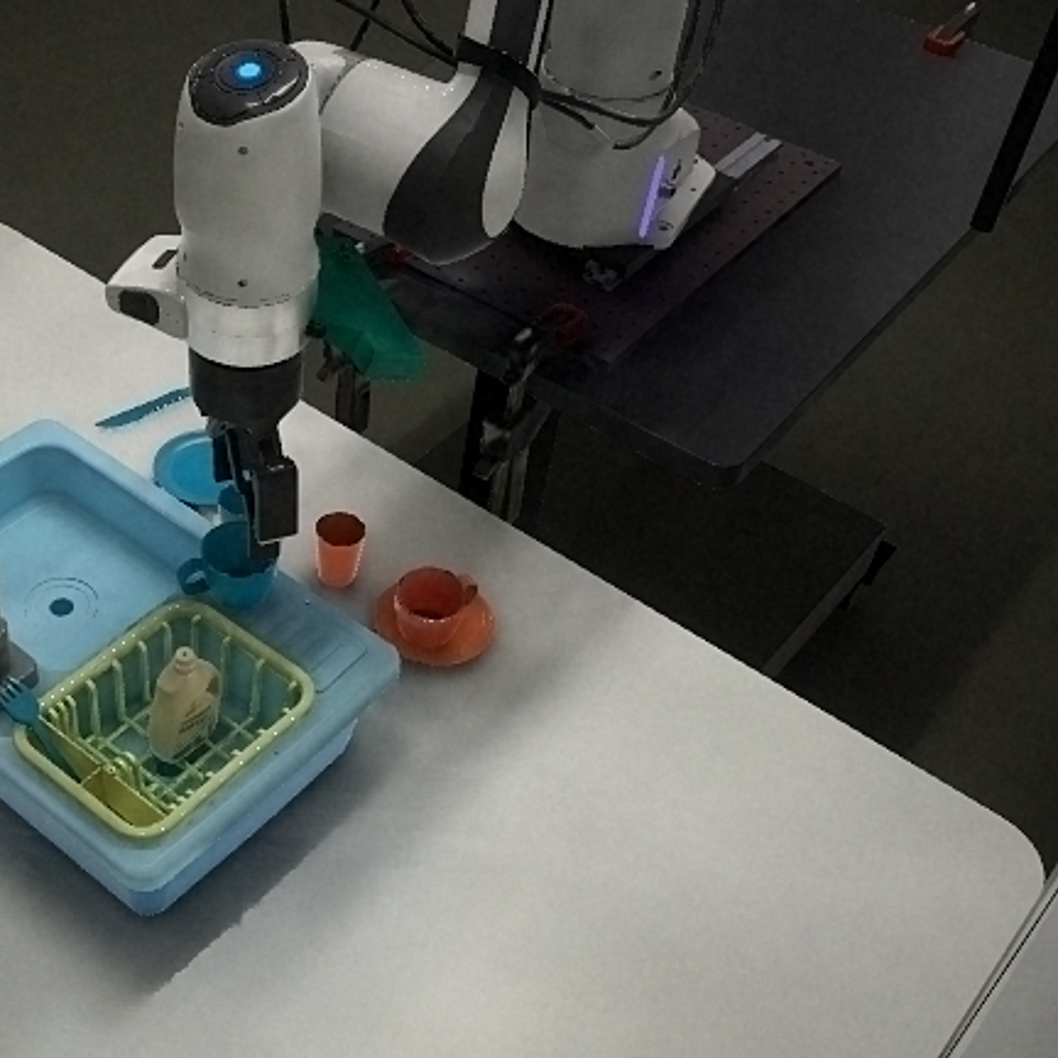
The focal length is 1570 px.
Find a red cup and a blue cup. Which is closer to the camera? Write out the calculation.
Red cup: pixel (420, 613), depth ≈ 128.6 cm
Blue cup: pixel (224, 559), depth ≈ 116.5 cm
Compare the depths: 116.5 < 128.6
Closer to the camera: blue cup
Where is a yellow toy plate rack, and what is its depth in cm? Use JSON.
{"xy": [116, 806], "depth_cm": 106.0}
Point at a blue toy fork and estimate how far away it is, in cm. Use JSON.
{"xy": [28, 704], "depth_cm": 105.9}
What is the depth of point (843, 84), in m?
1.759
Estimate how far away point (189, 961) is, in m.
1.053
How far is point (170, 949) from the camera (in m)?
1.059
